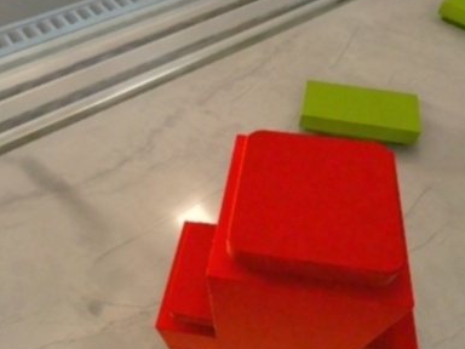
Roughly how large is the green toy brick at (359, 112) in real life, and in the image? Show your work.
Actual span ≈ 6.3 cm
Edge pixels: (302, 105), (420, 121)
Apparent span = √((420 − 302)² + (121 − 105)²) = 119 px
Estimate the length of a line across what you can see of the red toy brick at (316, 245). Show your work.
Actual span ≈ 3.0 cm
Edge pixels: (215, 234), (407, 256)
Apparent span = √((407 − 215)² + (256 − 234)²) = 193 px
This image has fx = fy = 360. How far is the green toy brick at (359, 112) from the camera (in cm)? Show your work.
Depth = focal length × actual span / apparent span = 360 × 6.3 / 119 = 19.1 cm
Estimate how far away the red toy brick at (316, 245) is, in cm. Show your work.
Depth = focal length × actual span / apparent span = 360 × 3.0 / 193 = 5.6 cm
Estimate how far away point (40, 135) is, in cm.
21.6
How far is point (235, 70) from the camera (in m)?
0.243
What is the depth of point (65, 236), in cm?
17.0
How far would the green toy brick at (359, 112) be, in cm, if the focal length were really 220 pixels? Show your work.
Depth = focal length × actual span / apparent span = 220 × 6.3 / 119 = 11.6 cm
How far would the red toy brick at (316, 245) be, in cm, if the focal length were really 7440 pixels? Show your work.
Depth = focal length × actual span / apparent span = 7440 × 3.0 / 193 = 115.6 cm
